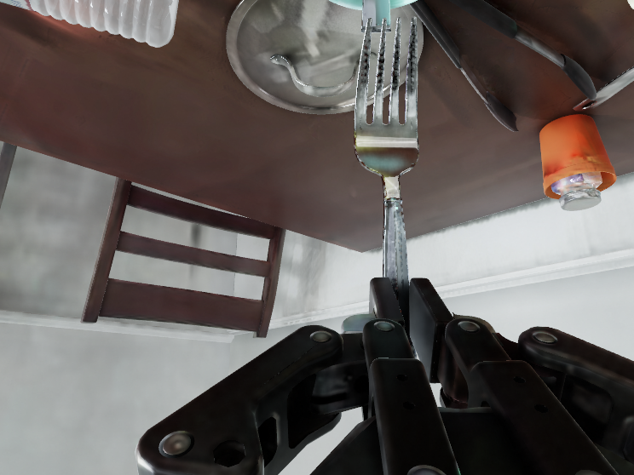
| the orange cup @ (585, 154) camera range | 20 inches |
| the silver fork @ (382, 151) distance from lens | 7 inches |
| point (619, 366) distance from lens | 4 inches |
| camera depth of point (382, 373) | 4 inches |
